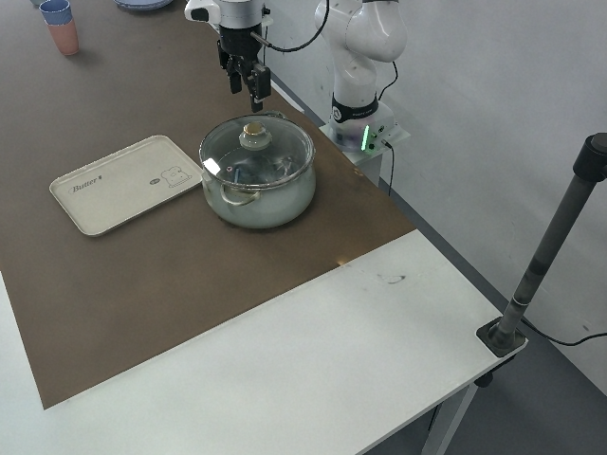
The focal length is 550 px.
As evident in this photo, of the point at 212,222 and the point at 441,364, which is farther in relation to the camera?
the point at 212,222

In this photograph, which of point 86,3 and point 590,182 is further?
point 86,3

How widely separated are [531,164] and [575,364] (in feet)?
2.264

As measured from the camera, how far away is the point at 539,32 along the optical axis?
1.457 metres

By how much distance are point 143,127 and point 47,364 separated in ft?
2.231

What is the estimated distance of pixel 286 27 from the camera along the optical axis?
266.6 cm

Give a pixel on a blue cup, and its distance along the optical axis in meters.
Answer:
(53,17), 1.573 meters

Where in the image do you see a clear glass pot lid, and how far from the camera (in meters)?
(268, 147), 1.131 meters

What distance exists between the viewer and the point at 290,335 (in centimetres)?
103.5

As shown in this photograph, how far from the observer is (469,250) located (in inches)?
81.74

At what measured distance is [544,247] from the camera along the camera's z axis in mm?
815

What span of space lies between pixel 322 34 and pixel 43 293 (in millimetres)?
882

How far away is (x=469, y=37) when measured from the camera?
1677mm

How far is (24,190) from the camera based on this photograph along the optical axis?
127.7 cm

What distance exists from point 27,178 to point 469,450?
1.412 m

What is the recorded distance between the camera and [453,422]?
1.286 m

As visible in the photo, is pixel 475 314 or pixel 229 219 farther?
pixel 229 219

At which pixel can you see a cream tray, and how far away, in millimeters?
(138, 177), 1303 millimeters

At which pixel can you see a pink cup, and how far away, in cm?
(70, 45), 165.2 cm

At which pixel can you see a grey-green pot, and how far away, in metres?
(241, 209), 1.131 metres

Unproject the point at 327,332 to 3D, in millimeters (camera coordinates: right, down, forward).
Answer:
(45, 197, 1040)

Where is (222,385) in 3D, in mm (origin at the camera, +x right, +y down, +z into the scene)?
(-141, 275, 966)
